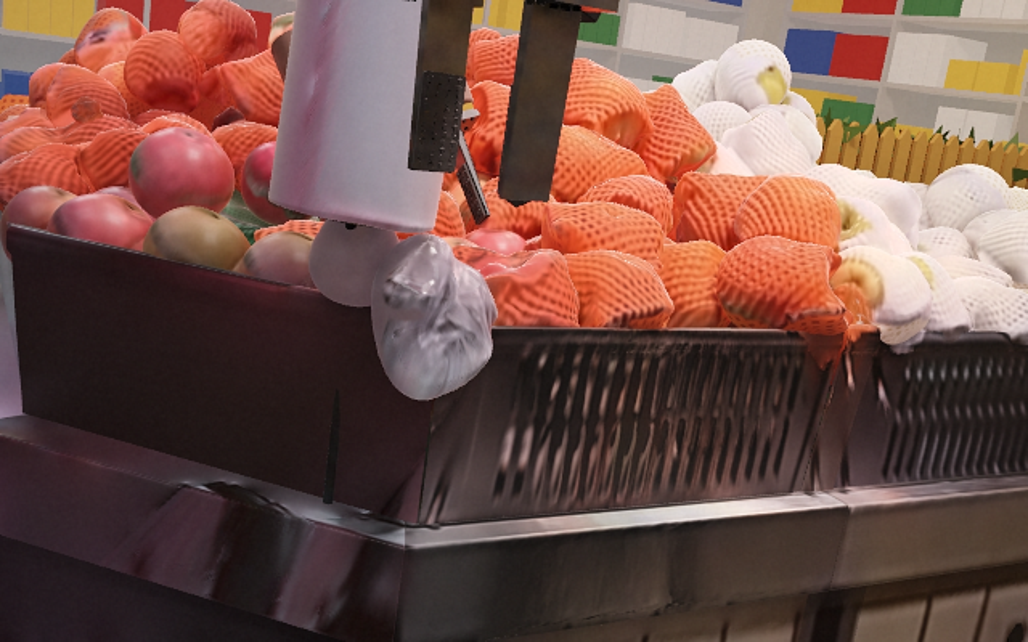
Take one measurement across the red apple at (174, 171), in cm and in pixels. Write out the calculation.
Real size ≈ 8.2 cm
Endpoints: (128, 176), (232, 166)
Size in the image = √((232 - 128)² + (176 - 166)²) = 104 px
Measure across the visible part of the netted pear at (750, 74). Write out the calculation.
Real size ≈ 9.1 cm
Endpoints: (714, 84), (789, 65)
Size in the image = √((789 - 714)² + (84 - 65)²) = 77 px
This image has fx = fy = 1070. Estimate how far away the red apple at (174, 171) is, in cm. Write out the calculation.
Distance from the camera = focal length · real size / size in the image = 1070 · 8.2 / 104 = 84.4 cm
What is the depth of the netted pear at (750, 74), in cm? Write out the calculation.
Distance from the camera = focal length · real size / size in the image = 1070 · 9.1 / 77 = 126.5 cm
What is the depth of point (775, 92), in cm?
129.5
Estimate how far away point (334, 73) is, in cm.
65.0
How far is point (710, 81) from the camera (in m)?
1.34
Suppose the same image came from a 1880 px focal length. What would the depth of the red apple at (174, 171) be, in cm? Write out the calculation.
Distance from the camera = focal length · real size / size in the image = 1880 · 8.2 / 104 = 148.2 cm
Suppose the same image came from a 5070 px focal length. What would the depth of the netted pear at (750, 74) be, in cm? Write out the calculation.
Distance from the camera = focal length · real size / size in the image = 5070 · 9.1 / 77 = 599.2 cm
